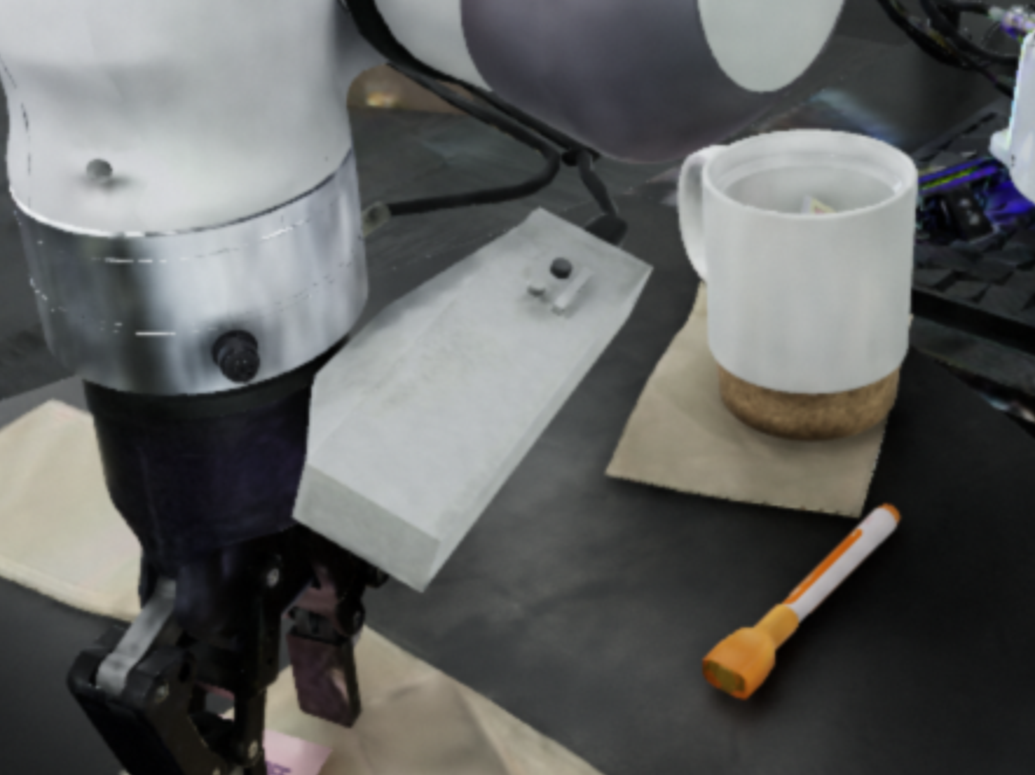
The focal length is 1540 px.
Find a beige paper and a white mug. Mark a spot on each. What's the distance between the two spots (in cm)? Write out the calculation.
Beige paper: at (663, 436), depth: about 67.2 cm
White mug: at (825, 368), depth: about 64.0 cm
Difference in the image plane: about 7.1 cm
Depth difference = 67.2 - 64.0 = 3.2 cm
Distance = sqrt(difference in the image plane^2 + depth difference^2) = sqrt(7.1^2 + 3.2^2) = 7.8 cm
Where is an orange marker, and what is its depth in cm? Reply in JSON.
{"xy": [858, 546], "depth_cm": 59.2}
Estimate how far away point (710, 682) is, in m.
0.546
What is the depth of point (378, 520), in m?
0.348
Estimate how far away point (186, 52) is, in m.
0.343
